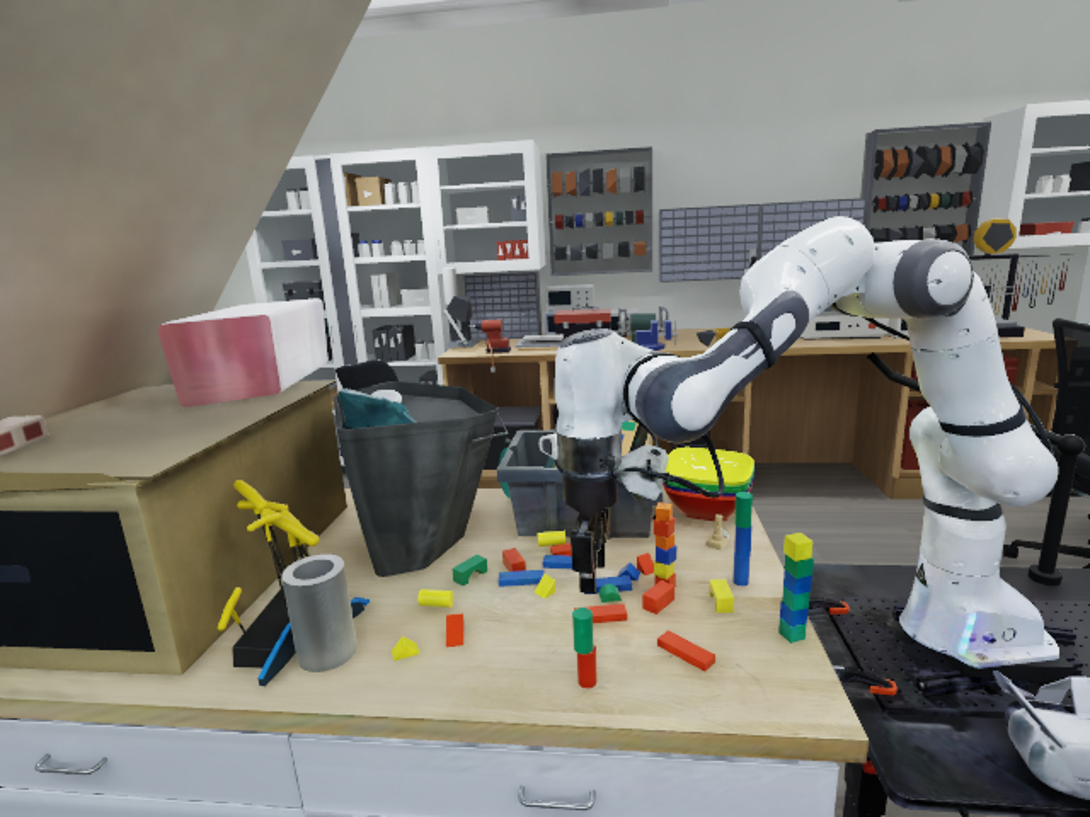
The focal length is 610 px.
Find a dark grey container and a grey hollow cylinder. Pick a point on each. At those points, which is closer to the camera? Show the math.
Dark grey container: pixel (447, 453), depth ≈ 121.6 cm
Grey hollow cylinder: pixel (324, 593), depth ≈ 93.4 cm
Depths: 93.4 < 121.6
Closer: grey hollow cylinder
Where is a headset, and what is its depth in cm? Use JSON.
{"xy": [1063, 736], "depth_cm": 80.2}
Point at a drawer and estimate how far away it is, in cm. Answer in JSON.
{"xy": [126, 753], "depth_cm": 95.4}
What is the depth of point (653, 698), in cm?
87.3
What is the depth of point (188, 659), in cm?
98.3
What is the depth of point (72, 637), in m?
0.973
